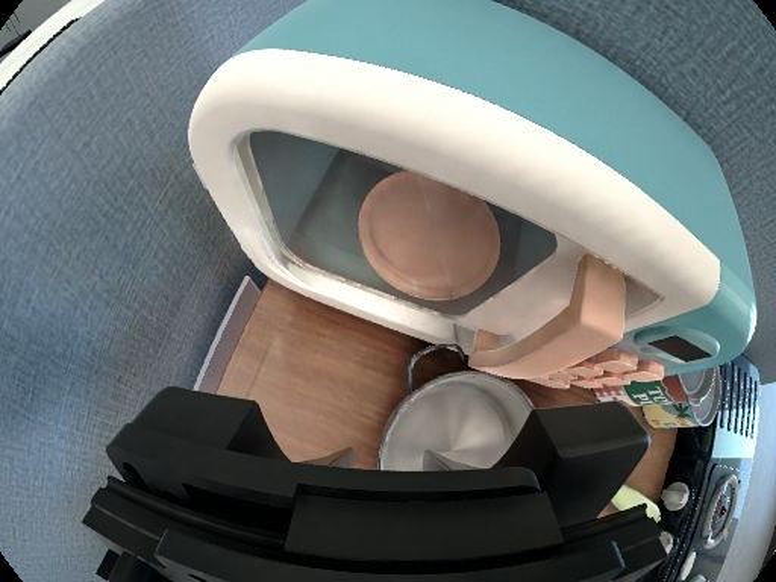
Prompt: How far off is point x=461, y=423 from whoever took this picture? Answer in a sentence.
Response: Measured from the camera, point x=461, y=423 is 18.6 cm away.

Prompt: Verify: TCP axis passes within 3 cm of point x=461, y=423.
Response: no

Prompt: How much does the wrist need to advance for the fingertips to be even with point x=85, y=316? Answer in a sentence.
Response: Only counting the approach direction, point x=85, y=316 is forward of the fingertip plane by 0.8 cm.

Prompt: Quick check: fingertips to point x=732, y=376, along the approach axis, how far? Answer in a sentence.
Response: The axial distance from the jaws to point x=732, y=376 is 4.5 cm.

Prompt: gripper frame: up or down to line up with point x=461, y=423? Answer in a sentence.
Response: In the gripper frame, pointing straight at point x=461, y=423 requires the gripper to move down.

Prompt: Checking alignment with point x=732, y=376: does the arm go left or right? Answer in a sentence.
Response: With the gripper as reference, point x=732, y=376 sits to the right.

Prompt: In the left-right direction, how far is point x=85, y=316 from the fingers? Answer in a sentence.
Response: The arm's lateral step to align the jaws with point x=85, y=316 is 17.9 cm left.

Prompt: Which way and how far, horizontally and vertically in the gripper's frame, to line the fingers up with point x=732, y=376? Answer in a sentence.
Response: The alignment correction needed for point x=732, y=376 in the gripper's frame is 35.0 cm right and 2.2 cm down.

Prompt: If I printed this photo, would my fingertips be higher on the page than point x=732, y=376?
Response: No.

